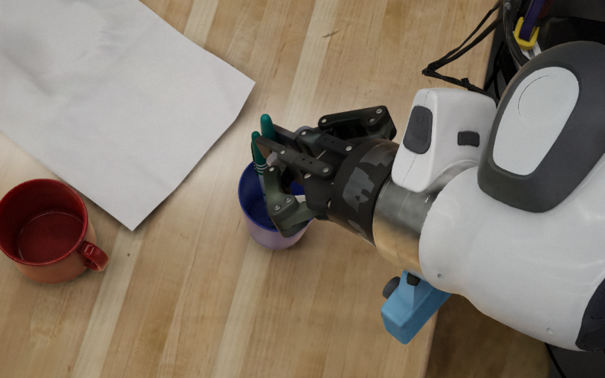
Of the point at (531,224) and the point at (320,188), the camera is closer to the point at (531,224).
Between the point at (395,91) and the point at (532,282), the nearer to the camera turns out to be the point at (532,282).
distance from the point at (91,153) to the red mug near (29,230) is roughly 102 mm
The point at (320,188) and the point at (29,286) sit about 384 mm from each other.
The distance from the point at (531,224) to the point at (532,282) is 35 mm.
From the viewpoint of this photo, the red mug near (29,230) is 974 mm away.
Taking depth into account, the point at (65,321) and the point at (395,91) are 425 mm apart.
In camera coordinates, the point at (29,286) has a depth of 959 mm.
